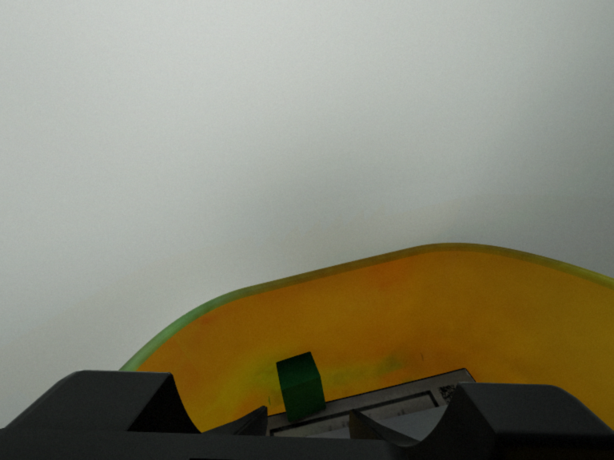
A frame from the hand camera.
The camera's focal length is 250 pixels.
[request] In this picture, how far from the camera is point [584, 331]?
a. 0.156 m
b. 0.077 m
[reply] a. 0.156 m
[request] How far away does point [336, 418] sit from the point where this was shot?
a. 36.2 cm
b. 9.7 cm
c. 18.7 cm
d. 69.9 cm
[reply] c. 18.7 cm
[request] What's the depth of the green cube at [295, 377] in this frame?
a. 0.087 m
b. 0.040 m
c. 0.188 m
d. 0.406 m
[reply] c. 0.188 m
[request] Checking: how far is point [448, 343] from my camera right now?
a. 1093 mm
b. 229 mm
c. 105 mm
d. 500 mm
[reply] b. 229 mm
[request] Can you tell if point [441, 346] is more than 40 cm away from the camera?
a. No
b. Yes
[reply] a. No
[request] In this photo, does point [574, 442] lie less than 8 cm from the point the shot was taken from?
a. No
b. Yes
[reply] b. Yes
